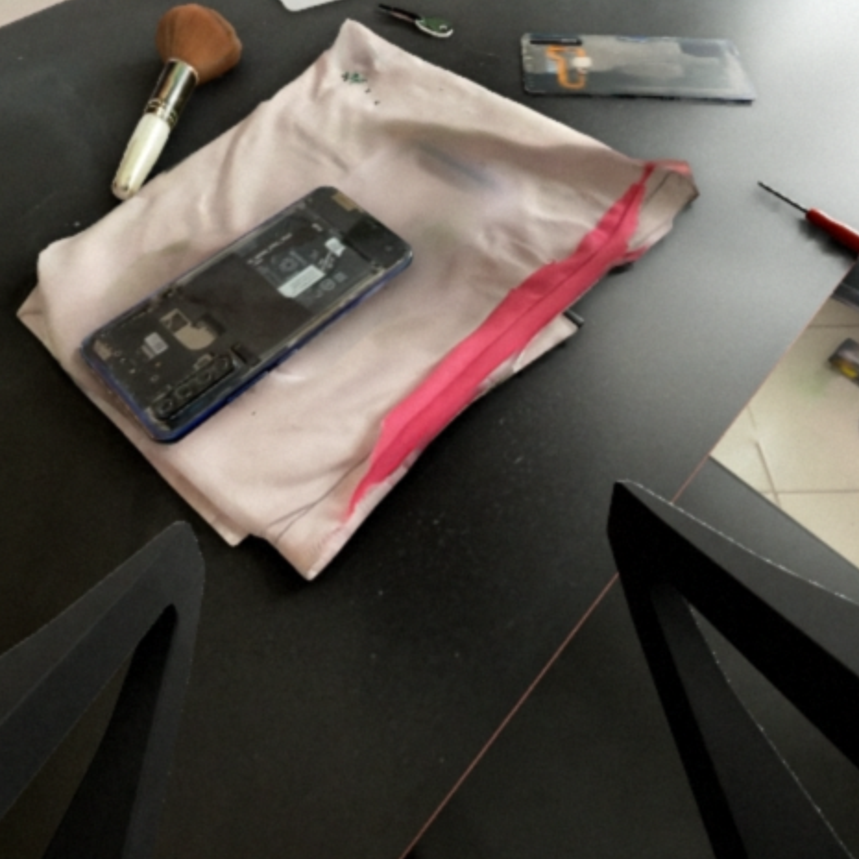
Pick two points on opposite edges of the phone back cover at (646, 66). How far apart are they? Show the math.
True size ~ 15.7 cm
Edges: (523, 62), (746, 70)
Apparent size = sqrt((746 - 523)**2 + (70 - 62)**2) = 223 px
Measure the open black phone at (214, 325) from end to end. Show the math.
True size ~ 15.8 cm
Edges: (117, 400), (365, 211)
Apparent size = sqrt((365 - 117)**2 + (400 - 211)**2) = 312 px
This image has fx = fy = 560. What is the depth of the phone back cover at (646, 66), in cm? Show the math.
Distance = focal length * true size / apparent size = 560 * 15.7 / 223 = 39.4 cm
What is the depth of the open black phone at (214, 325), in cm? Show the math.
Distance = focal length * true size / apparent size = 560 * 15.8 / 312 = 28.4 cm
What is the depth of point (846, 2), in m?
0.44
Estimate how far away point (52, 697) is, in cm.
6.7
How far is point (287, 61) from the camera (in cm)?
39.9
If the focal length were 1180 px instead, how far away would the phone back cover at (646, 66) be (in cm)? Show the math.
Distance = focal length * true size / apparent size = 1180 * 15.7 / 223 = 83.1 cm
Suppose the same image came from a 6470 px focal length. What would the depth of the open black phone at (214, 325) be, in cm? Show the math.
Distance = focal length * true size / apparent size = 6470 * 15.8 / 312 = 327.6 cm
